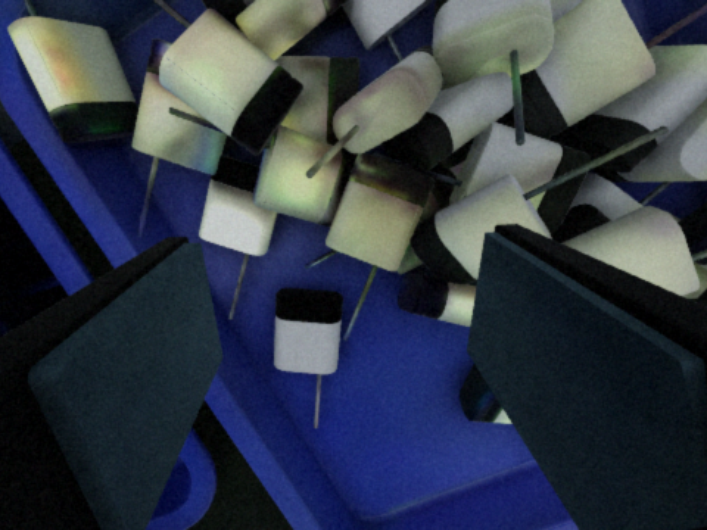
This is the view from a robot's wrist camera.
Which one is deeper in the image, the white cap located at (318, 317) or the spot at (542, 498)? Return JSON. -> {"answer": "spot at (542, 498)"}
Find the depth of the spot at (283, 504). I need it in millimeters. Return JSON. -> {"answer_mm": 197}
What distance is the spot at (536, 122) from the camera at, in millimeters? Return JSON. -> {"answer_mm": 157}
How far are the spot at (542, 498) and the white cap located at (318, 317) from each other, in millimeters? Return JSON. -> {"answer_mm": 184}
The spot at (152, 11) — depth, in millimeters? Return JSON. -> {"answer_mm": 159}
Which sits further from the lens, the spot at (547, 24) or the spot at (177, 220)? Return JSON. -> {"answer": "spot at (177, 220)"}
What's the range from the camera to the spot at (55, 143), in millimeters? Return JSON. -> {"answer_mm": 142}
